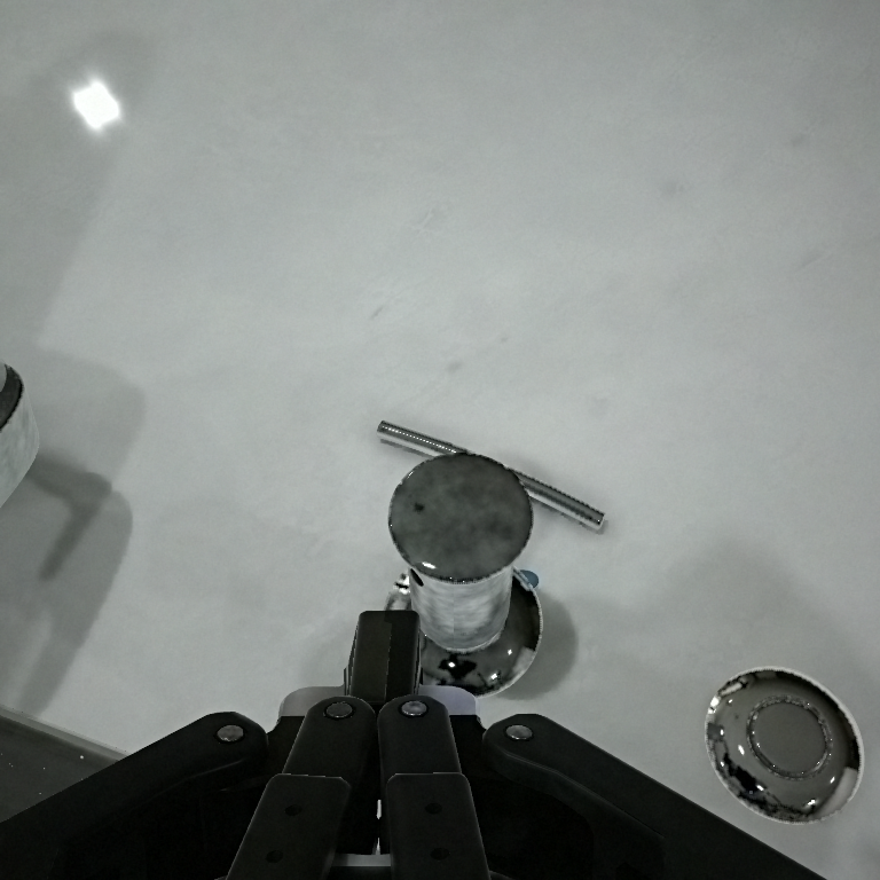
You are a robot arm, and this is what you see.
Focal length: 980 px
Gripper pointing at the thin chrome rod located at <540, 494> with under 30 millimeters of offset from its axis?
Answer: No.
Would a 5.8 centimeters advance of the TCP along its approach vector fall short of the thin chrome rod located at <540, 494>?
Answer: Yes.
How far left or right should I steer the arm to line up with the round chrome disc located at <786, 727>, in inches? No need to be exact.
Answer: 5 inches right.
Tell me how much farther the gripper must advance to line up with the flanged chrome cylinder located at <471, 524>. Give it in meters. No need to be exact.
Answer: Around 0.05 meters to go.
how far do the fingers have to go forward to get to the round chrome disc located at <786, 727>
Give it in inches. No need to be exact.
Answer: 3 inches or so.
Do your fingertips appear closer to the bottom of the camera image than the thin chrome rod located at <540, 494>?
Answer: Yes.
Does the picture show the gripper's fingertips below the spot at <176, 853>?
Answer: No.
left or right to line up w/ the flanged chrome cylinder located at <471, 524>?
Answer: Easy: right.
